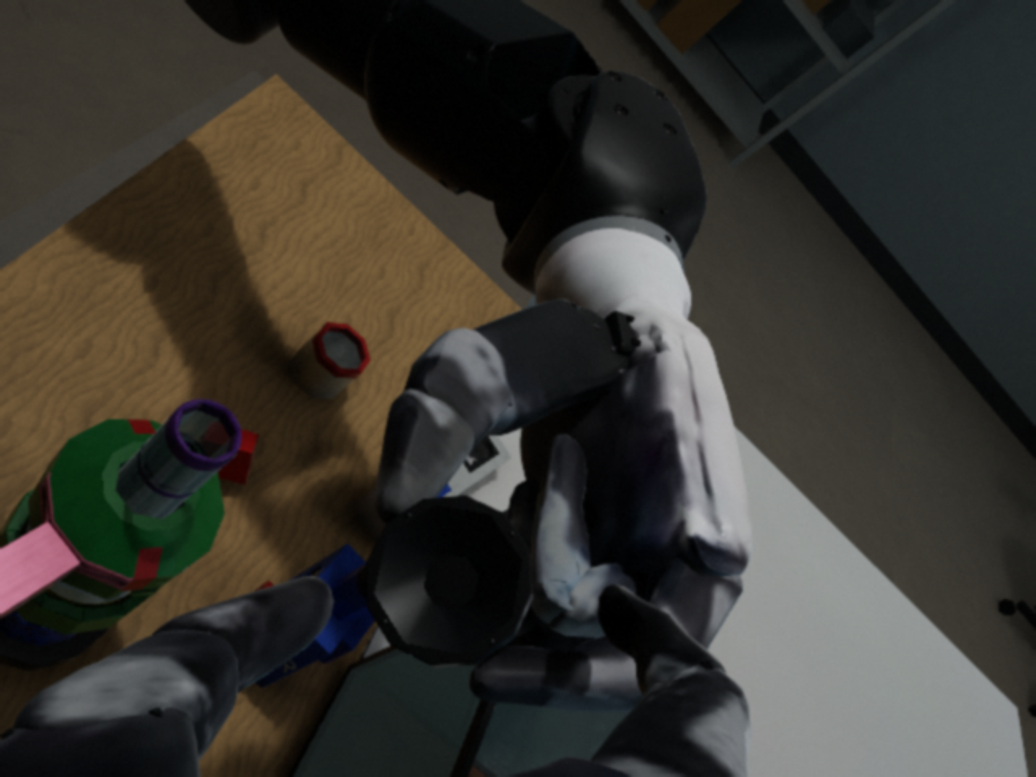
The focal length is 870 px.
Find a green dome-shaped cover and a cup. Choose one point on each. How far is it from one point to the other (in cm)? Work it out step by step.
Green dome-shaped cover: pixel (94, 507), depth ≈ 29.7 cm
Cup: pixel (324, 358), depth ≈ 52.7 cm
Offset in the image plane ≈ 6.5 cm
Depth offset = 52.7 - 29.7 = 23.0 cm
Distance = √(offset in the image plane² + depth offset²) = √(6.5² + 23.0²) = 23.9 cm
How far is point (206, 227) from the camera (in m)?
0.559
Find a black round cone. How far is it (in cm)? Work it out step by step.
Location: (428, 594)
Edges: (412, 655), (487, 505)
Apparent size = √((487 - 412)² + (655 - 505)²) = 168 px
Actual size ≈ 3.4 cm
Depth = focal length × actual size / apparent size = 870 × 3.4 / 168 = 17.6 cm
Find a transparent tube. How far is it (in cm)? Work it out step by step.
Location: (149, 475)
Edges: (153, 433), (203, 483)
Apparent size = √((203 - 153)² + (483 - 433)²) = 71 px
Actual size ≈ 2.3 cm
Depth = focal length × actual size / apparent size = 870 × 2.3 / 71 = 28.2 cm
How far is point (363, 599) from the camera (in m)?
0.396
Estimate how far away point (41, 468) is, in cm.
42.4
